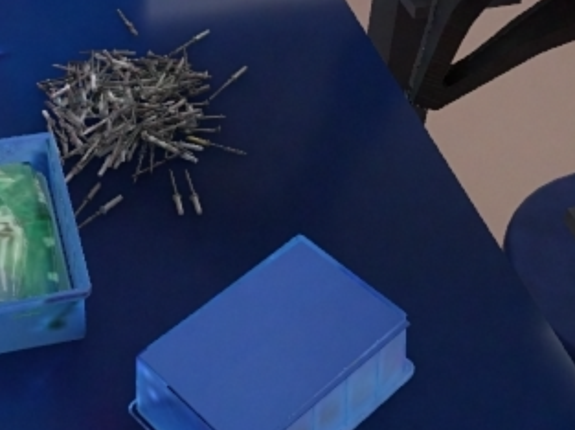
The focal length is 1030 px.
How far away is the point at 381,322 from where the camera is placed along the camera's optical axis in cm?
60.6

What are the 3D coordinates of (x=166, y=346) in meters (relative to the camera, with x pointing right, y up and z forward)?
(-0.068, -0.073, 0.578)

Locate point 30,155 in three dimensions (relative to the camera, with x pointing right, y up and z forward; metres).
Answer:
(-0.177, 0.040, 0.691)

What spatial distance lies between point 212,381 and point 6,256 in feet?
0.483

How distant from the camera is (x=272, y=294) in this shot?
61.2 centimetres

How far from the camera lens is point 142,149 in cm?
75.4

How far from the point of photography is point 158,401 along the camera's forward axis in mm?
577

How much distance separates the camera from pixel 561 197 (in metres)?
1.169

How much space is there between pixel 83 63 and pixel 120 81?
5.3 cm

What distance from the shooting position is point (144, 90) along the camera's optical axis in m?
0.789

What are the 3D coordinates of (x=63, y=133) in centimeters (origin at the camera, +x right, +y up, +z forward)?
(-16.9, 6.1, 76.0)

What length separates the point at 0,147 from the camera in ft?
2.228

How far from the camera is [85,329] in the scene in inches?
24.82

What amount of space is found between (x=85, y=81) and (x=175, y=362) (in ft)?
1.021

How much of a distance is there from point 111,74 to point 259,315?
286mm

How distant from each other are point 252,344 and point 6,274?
0.493 ft

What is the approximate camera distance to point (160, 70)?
82.0 cm
